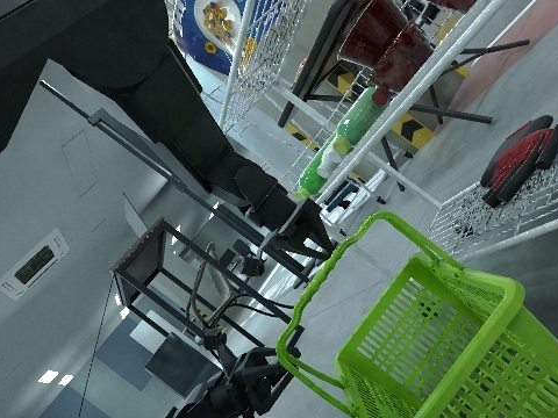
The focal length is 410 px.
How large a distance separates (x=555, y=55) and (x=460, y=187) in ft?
1.873

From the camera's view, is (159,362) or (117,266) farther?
(159,362)

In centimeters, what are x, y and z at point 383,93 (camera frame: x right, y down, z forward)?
(18.9, -21.0, 74.2)

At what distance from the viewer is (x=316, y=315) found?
1965mm

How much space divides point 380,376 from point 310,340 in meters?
1.052

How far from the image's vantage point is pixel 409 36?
2.071ft

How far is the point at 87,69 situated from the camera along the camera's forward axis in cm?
34.2

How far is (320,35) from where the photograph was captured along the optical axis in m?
1.533

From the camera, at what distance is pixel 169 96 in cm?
42.3

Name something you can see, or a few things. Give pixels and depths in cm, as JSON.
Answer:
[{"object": "green basket", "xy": [498, 293], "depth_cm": 46.6}, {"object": "wire rack", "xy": [276, 84], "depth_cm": 105.4}, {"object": "high table", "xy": [136, 282], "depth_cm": 185.8}]

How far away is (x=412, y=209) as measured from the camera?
171.0 centimetres

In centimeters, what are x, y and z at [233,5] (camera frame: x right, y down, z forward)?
(-8.9, -39.3, 78.6)

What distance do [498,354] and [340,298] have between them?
113.5 centimetres

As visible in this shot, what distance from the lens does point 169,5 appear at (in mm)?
1059

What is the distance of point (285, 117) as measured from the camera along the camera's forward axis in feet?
6.535

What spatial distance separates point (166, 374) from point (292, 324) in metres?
1.692

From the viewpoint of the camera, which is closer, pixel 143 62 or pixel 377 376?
pixel 143 62

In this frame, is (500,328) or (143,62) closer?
(143,62)
